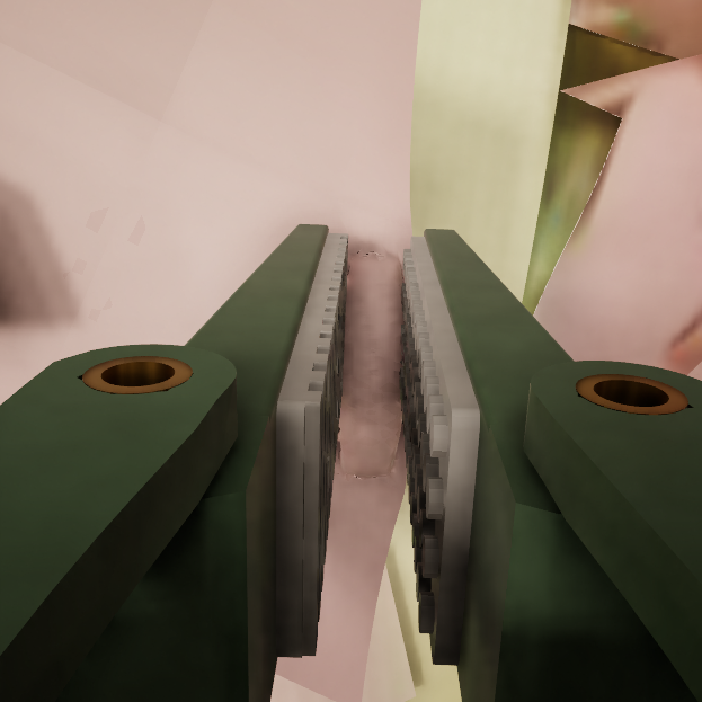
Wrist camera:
Measured from the camera, the surface at 326,36 is 12.1 cm away.
In terms of distance to the camera, between the surface at 250,347 and the surface at 354,230 the larger belongs to the surface at 354,230.
Measured from the camera, the surface at 32,185 is 11.7 cm away.
In this image, the depth of the surface at 416,86 is roughly 22.4 cm.
In camera coordinates, the surface at 440,313 has a depth of 7.9 cm.
Measured in 3D, the distance from the surface at 32,185 to the surface at 354,230 is 4.9 cm.
In this image, the depth of the surface at 331,266 is roughly 9.7 cm.
